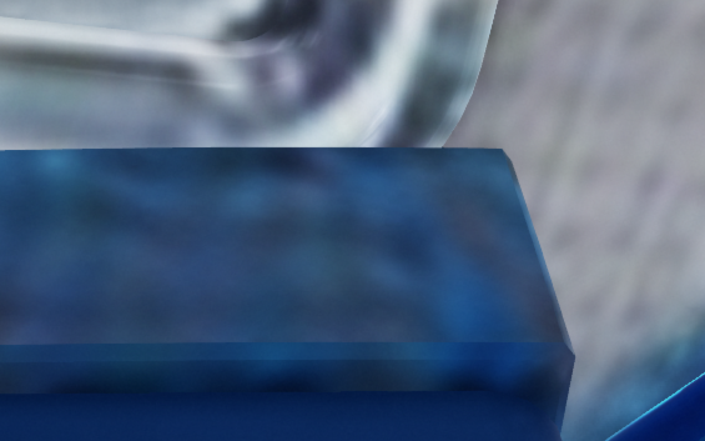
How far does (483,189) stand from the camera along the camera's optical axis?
0.143 m

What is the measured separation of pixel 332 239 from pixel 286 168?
0.50 inches

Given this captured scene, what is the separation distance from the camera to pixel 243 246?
0.435 ft

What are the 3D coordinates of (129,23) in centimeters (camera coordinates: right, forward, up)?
(-3.0, 20.1, 2.7)

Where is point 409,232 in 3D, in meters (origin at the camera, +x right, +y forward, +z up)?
(0.005, 0.136, -0.001)

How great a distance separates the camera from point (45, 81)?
0.659 ft

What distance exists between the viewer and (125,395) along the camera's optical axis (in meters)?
0.122

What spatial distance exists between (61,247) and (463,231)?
3.6 centimetres

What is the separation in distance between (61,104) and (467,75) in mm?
54

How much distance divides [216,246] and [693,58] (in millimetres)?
104

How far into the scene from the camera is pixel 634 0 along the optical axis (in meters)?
0.209

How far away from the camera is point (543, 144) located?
0.220 meters

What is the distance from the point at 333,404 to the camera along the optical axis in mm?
123

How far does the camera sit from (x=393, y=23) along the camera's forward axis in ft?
0.632

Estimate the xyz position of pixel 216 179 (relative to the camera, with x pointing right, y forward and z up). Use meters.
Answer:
(-0.013, 0.142, 0.004)

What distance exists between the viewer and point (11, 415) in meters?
0.119

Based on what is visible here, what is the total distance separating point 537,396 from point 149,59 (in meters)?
0.096
